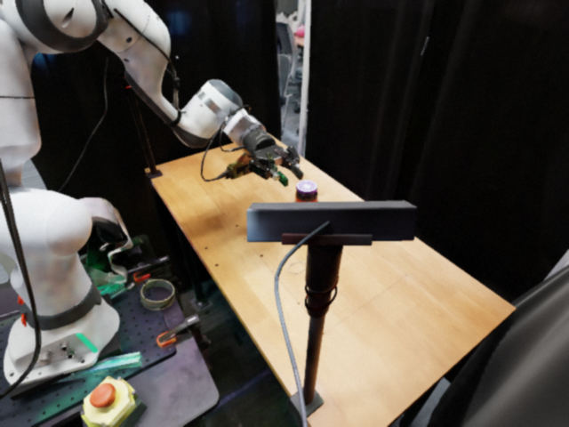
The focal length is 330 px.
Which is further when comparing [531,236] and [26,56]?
[531,236]

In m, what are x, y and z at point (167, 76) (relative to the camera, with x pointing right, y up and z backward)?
(-0.442, 0.519, -1.252)

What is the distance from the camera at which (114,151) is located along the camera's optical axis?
4.217ft

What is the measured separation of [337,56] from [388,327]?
1095mm

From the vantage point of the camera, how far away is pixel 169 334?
76.8 cm

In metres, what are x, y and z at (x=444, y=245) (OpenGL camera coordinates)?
(0.623, -0.126, -1.286)

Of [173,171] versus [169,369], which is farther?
[173,171]

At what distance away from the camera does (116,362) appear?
0.71 m

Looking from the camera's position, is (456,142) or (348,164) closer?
(456,142)

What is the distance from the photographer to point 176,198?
3.934 ft

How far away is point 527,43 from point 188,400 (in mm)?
1171

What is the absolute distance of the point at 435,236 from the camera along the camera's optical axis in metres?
1.32

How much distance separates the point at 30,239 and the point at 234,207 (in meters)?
0.70

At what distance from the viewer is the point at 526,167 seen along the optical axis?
0.95m

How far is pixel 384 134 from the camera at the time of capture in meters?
1.29

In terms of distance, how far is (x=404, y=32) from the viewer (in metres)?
1.07

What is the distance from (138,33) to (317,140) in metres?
1.23
